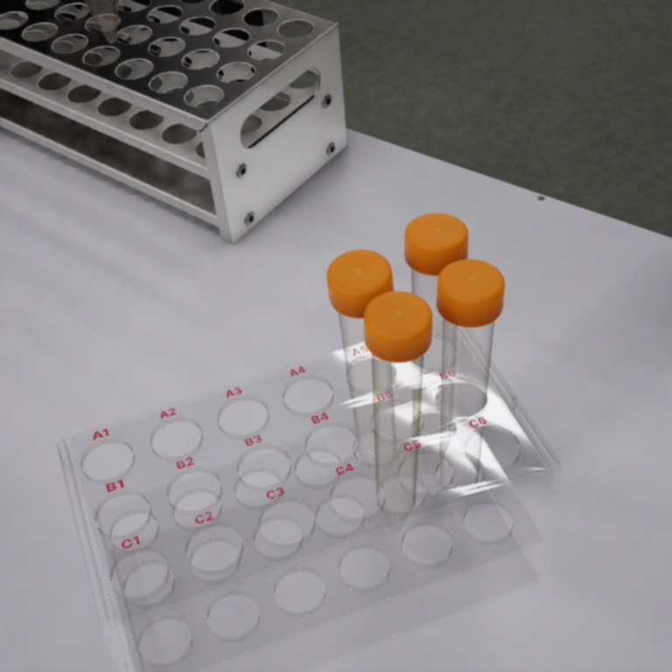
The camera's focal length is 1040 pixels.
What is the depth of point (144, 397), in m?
0.467
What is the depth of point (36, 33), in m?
0.667
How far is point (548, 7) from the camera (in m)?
1.942
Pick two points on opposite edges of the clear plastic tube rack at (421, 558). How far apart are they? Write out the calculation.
Actual size ≈ 15.1 cm
Edge pixels: (90, 584), (544, 439)
Apparent size = √((544 − 90)² + (584 − 439)²) = 477 px
